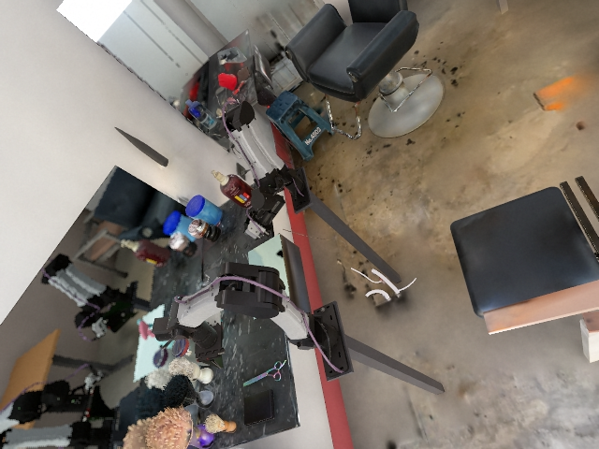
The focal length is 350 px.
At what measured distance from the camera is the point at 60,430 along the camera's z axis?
0.86 meters

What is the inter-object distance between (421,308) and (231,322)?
1135 mm

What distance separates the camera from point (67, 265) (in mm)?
1074

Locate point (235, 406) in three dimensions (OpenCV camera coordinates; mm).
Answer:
(-203, 575, 1118)

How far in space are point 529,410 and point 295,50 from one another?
244.2 centimetres

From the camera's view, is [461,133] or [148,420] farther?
[461,133]

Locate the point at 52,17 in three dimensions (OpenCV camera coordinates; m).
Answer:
(-1.085, -0.912, 1.556)

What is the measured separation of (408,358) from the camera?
6.154 feet

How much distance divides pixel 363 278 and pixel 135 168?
1.46 metres

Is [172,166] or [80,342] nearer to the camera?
[80,342]

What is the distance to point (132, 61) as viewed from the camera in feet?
6.26

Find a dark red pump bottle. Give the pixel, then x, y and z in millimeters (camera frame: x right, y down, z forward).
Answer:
(234, 186), at (-270, -157, 1466)

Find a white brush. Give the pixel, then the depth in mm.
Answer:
(196, 374), 1168 mm

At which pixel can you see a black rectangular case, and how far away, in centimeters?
(262, 403), 104.8 centimeters

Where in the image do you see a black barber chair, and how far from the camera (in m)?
(328, 39), 2.480 m

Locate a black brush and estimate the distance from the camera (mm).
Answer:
(178,388), 1067 mm

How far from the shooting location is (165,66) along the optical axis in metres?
2.18

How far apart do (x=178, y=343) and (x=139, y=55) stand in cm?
165.3

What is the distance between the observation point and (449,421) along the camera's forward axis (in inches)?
64.58

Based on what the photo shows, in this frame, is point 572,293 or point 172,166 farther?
point 172,166

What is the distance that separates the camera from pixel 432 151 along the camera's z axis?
238.0cm

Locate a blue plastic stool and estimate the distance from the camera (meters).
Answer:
(284,102), 2.950 meters

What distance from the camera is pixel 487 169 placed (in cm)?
208.3
